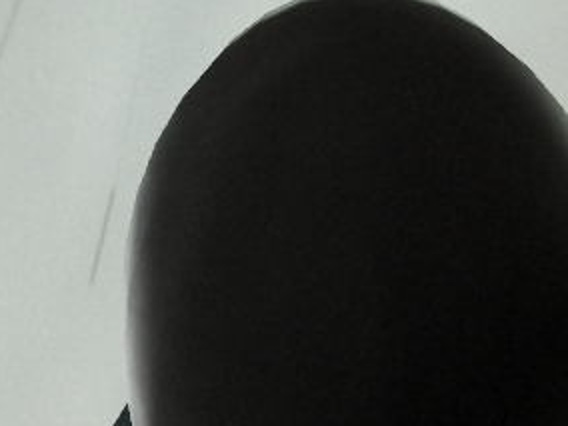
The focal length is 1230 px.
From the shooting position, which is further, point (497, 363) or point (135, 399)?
point (135, 399)

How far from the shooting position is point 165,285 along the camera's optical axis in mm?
149

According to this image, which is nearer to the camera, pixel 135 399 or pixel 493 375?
pixel 493 375

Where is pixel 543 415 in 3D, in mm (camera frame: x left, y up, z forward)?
(-31, -24, 148)

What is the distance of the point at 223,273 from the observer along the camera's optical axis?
0.14 m

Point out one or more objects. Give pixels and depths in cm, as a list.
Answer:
- black computer mouse (313, 365): 14.1 cm

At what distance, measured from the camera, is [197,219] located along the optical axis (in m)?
0.14

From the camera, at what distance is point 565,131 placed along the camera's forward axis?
5.83 inches

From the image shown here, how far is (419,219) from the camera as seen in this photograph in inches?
5.36

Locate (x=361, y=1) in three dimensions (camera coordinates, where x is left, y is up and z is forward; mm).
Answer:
(-9, 24, 141)

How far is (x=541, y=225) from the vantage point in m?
0.14

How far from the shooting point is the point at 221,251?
5.58 inches

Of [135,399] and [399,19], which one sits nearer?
[399,19]

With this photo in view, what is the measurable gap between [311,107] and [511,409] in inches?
1.71

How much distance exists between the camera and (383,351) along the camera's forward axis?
0.458 feet

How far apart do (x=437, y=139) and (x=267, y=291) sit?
2.6 cm

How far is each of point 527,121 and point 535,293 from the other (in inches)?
0.79

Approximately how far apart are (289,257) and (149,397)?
3.2 cm
